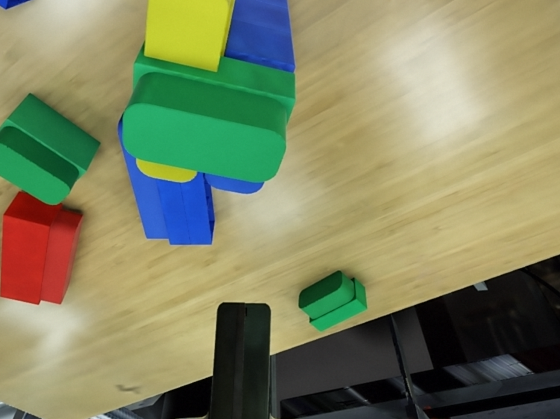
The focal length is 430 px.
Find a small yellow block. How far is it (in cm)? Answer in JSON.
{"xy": [193, 10], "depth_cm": 15.3}
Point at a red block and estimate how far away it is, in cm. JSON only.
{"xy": [24, 257], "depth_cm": 39.6}
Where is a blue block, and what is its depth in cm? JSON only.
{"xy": [280, 18], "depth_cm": 22.9}
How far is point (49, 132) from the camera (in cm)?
31.6
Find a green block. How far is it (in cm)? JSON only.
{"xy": [170, 96], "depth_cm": 15.3}
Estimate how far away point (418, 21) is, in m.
0.288
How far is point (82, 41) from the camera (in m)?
0.298
